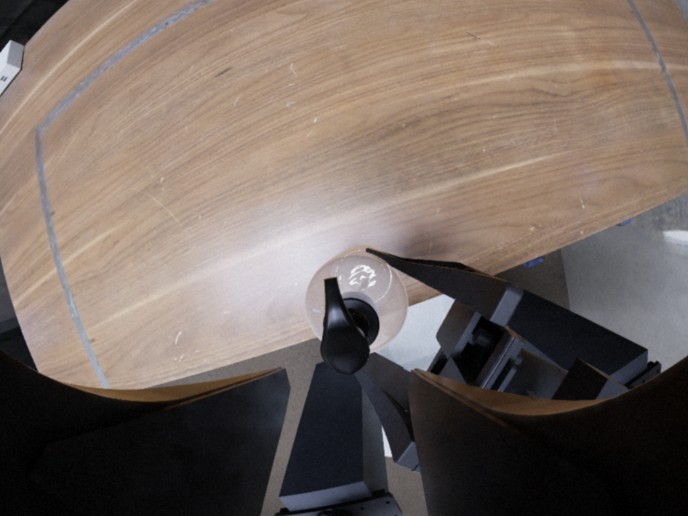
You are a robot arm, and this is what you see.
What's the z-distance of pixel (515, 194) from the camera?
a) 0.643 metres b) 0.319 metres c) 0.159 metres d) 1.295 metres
b)

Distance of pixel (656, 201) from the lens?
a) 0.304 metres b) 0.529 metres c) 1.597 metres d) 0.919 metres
a)

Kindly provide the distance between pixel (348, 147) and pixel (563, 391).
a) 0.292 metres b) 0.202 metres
a)

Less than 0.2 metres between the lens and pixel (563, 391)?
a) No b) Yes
b)

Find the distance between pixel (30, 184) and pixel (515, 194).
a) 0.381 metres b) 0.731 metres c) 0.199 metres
b)

